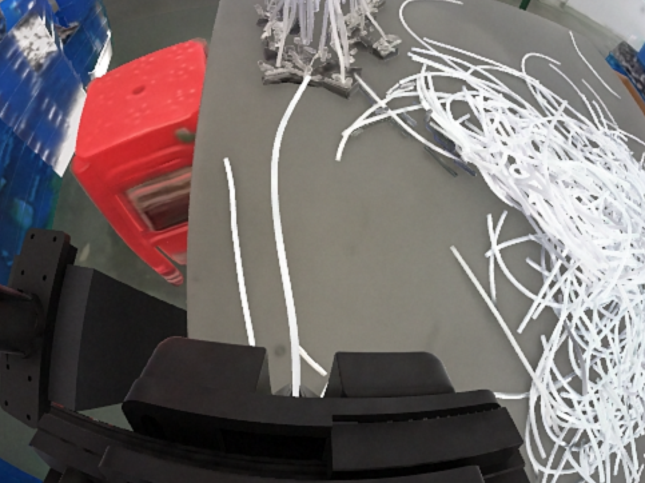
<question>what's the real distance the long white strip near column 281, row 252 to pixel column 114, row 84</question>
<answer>around 58.6 cm</answer>
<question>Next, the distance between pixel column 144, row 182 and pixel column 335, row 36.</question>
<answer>around 42.7 cm</answer>
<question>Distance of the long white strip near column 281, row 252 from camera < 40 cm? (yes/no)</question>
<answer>yes</answer>
